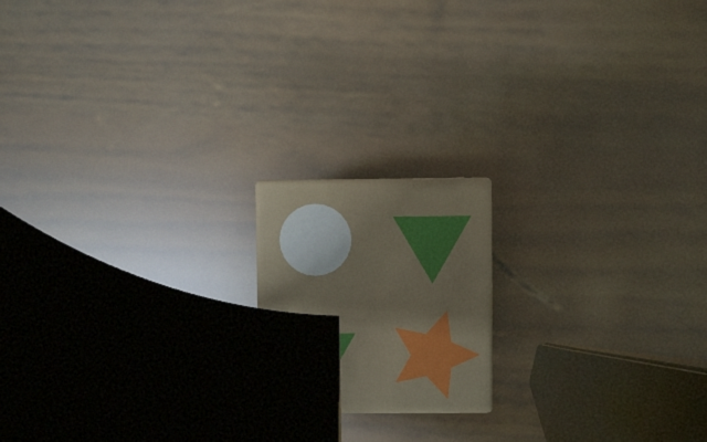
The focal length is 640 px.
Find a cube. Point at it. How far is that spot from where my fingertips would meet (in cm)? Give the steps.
Where the fingertips would meet: at (356, 361), depth ≈ 13.2 cm
Cube: at (331, 238), depth ≈ 13.2 cm
Ahead = object depth − fingertip depth = 13.2 − 13.2 = 0.0 cm
Right of the fingertips ≈ -0.5 cm
Down from the fingertips ≈ -2.5 cm
Distance = √(ahead² + right² + down²) = √(0.0² + (-0.5)² + (-2.5)²) = 2.5 cm
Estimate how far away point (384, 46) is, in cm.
18.0
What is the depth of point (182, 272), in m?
0.183
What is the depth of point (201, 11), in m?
0.180
